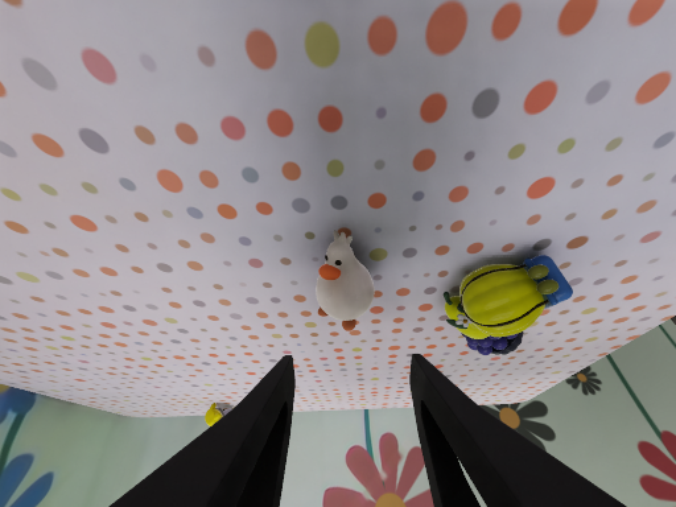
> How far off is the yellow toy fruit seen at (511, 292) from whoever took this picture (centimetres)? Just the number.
12.7
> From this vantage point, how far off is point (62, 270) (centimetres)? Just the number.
14.7
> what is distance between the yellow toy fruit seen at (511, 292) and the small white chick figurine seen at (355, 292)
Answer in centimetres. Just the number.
6.9
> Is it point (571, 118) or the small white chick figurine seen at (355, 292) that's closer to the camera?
point (571, 118)
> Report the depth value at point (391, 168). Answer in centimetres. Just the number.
10.1
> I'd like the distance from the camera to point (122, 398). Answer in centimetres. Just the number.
36.3
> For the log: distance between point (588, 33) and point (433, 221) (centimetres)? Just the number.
6.8
